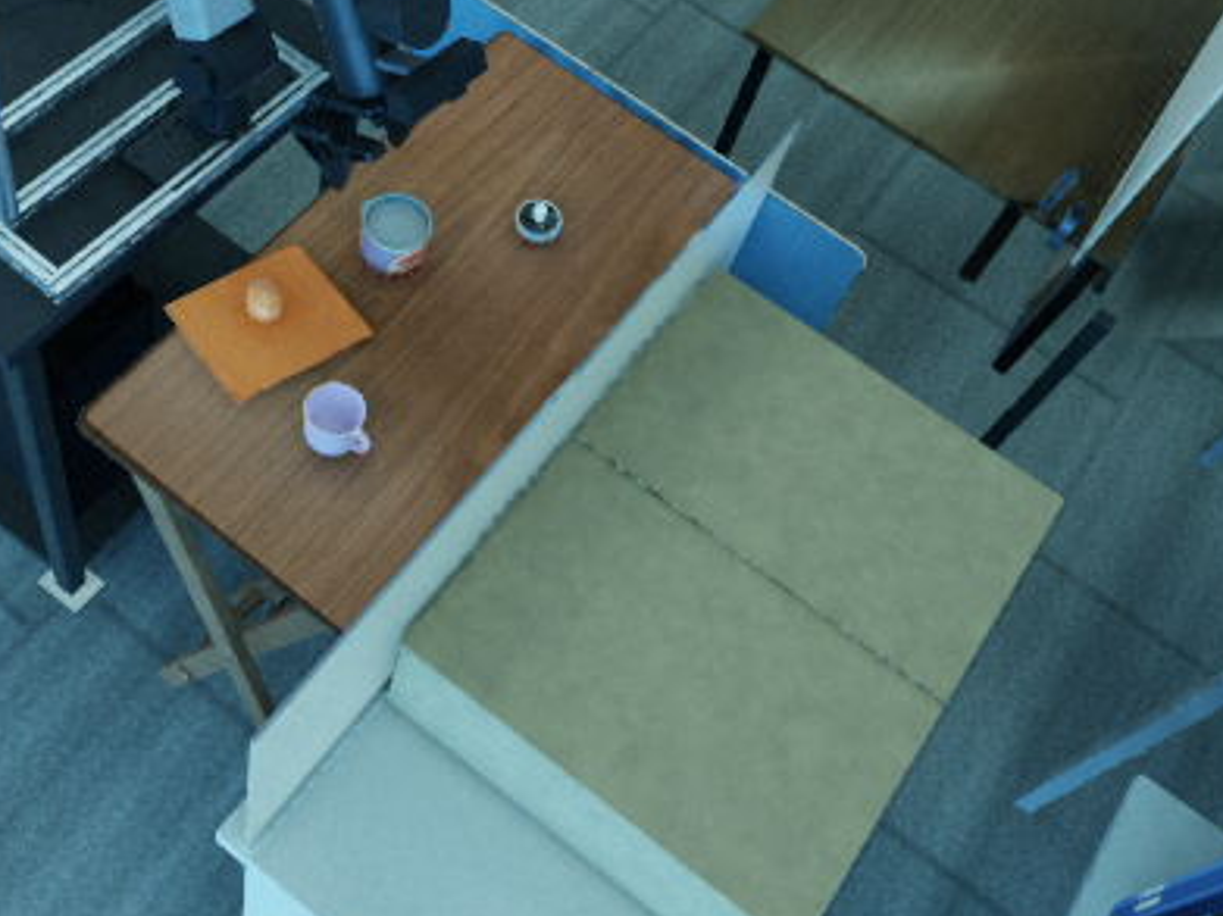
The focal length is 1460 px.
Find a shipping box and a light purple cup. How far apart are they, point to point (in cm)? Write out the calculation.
Shipping box: pixel (764, 711), depth ≈ 118.4 cm
Light purple cup: pixel (345, 407), depth ≈ 128.8 cm
Difference in the image plane ≈ 42.5 cm
Depth difference = 128.8 − 118.4 = 10.4 cm
Straight-line distance = √(difference in the image plane² + depth difference²) = √(42.5² + 10.4²) = 43.8 cm
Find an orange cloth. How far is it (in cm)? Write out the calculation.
Location: (317, 326)
Edges: (199, 356), (334, 285)
Size in pixels = √((334 − 199)² + (356 − 285)²) = 153 px
Real size ≈ 14.3 cm
Depth = focal length × real size ÷ size in pixels = 1460 × 14.3 ÷ 153 = 136.5 cm
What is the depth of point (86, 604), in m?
1.87
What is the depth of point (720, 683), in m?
1.19
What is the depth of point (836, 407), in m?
1.34
